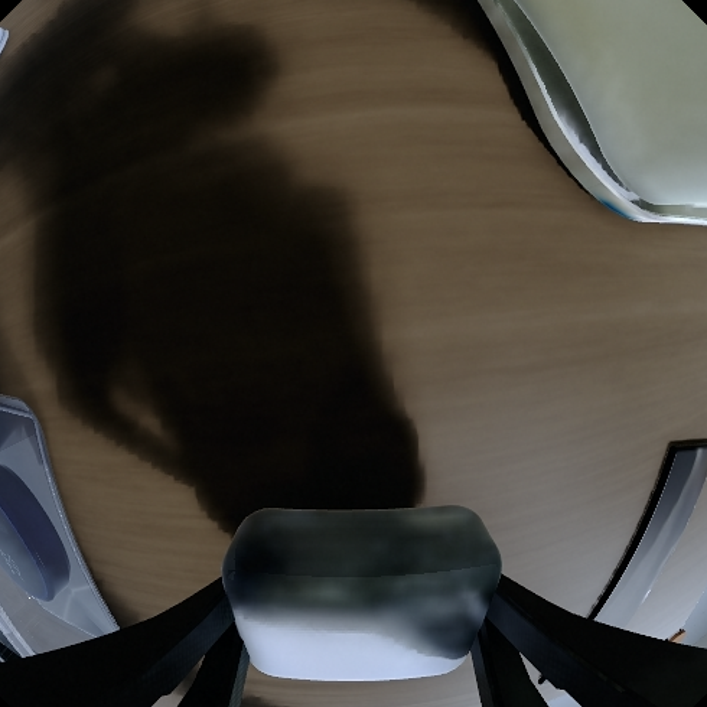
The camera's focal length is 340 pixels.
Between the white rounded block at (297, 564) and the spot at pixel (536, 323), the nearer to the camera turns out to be the white rounded block at (297, 564).
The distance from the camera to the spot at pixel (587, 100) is 7.0 cm.
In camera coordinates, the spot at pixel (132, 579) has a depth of 10.8 cm.
